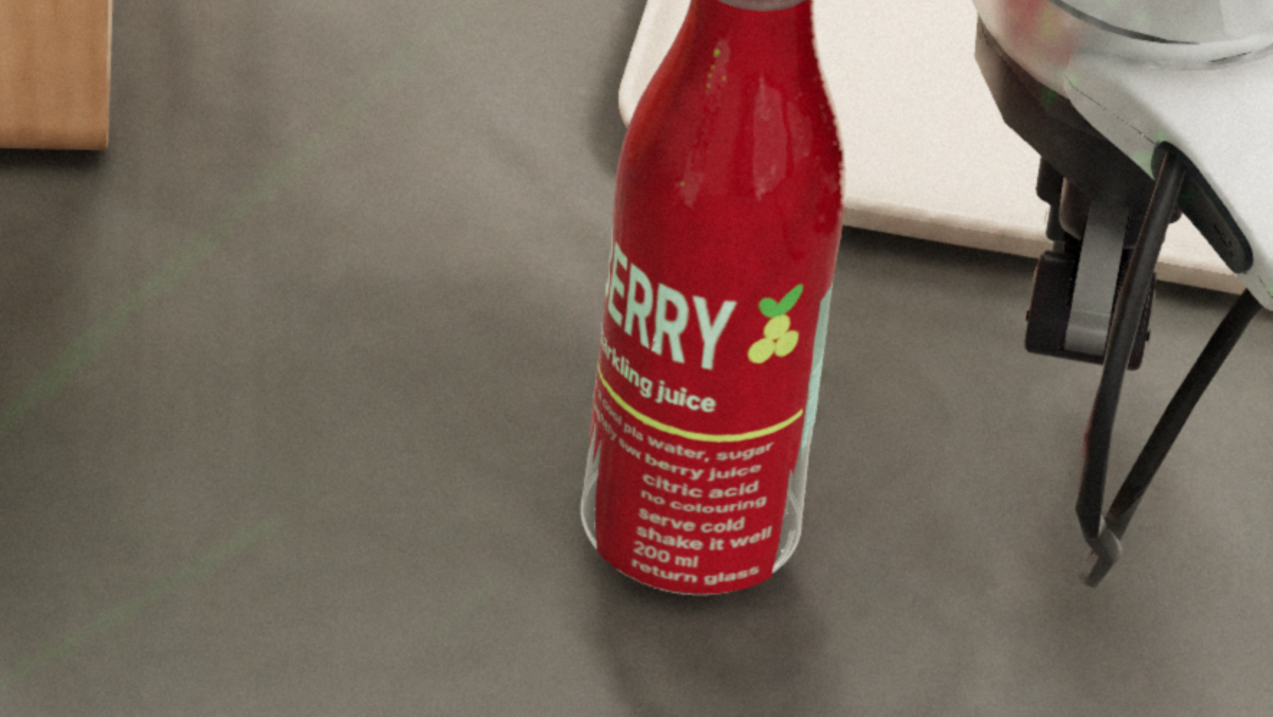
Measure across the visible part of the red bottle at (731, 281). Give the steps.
True size ≈ 5.1 cm
Edge pixels: (608, 269), (831, 292)
Size in the image = √((831 - 608)² + (292 - 269)²) = 224 px
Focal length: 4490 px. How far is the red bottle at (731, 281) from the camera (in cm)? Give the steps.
Distance from the camera = focal length · true size / size in the image = 4490 · 5.1 / 224 = 102.2 cm
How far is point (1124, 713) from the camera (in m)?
1.050
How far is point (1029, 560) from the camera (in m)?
1.087
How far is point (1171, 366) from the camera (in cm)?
114.7
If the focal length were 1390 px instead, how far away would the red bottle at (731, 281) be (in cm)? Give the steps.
Distance from the camera = focal length · true size / size in the image = 1390 · 5.1 / 224 = 31.6 cm
